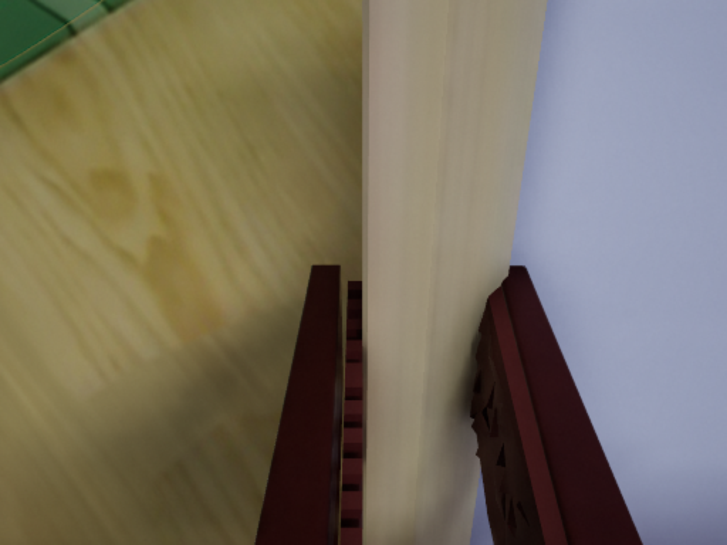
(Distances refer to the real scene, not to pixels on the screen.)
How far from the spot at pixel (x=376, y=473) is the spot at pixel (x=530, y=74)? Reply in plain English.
A string stretched from the spot at pixel (x=530, y=74) to the spot at pixel (x=376, y=473) would measure 5.5 centimeters.
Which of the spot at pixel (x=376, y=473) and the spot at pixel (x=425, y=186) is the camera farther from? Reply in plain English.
Of the spot at pixel (x=376, y=473) and the spot at pixel (x=425, y=186), the one with the larger depth is the spot at pixel (x=376, y=473).
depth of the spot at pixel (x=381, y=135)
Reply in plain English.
Seen from the camera, the spot at pixel (x=381, y=135) lies at a depth of 7.0 centimeters.
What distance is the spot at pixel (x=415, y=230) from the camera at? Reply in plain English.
The distance between the lens and the spot at pixel (x=415, y=230) is 7.7 centimeters.
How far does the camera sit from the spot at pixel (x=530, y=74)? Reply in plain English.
The distance from the camera to the spot at pixel (x=530, y=74) is 7.9 centimeters.
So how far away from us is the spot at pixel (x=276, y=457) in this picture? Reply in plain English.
From where the picture was taken, the spot at pixel (x=276, y=457) is about 7.1 centimeters away.
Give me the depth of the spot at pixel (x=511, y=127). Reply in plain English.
The spot at pixel (x=511, y=127) lies at roughly 8.1 centimeters from the camera.
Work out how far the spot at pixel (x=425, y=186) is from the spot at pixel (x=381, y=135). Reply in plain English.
The spot at pixel (x=381, y=135) lies at a distance from the spot at pixel (x=425, y=186) of about 0.7 centimeters.
